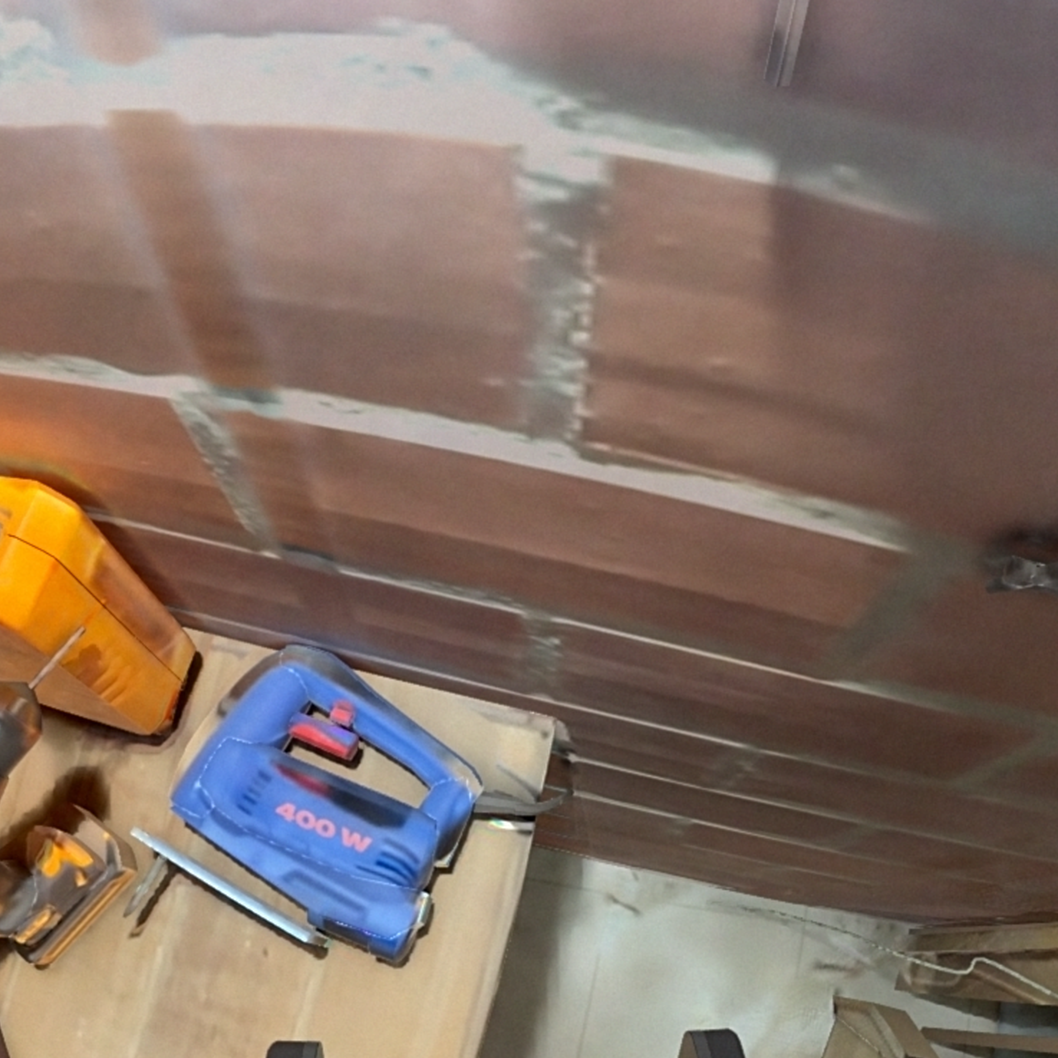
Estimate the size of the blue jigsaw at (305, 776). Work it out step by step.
Actual span ~ 19.0 cm
Opposite edges: (215, 704), (430, 876)
Span in the image = sqrt((430 - 215)**2 + (876 - 704)**2) = 275 px
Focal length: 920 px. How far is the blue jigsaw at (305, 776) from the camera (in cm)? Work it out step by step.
Depth = focal length * actual span / span in the image = 920 * 19.0 / 275 = 63.6 cm
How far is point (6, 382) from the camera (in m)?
0.389
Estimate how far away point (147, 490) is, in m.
0.467
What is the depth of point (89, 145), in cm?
23.1
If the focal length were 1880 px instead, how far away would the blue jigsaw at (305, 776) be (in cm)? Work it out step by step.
Depth = focal length * actual span / span in the image = 1880 * 19.0 / 275 = 129.9 cm
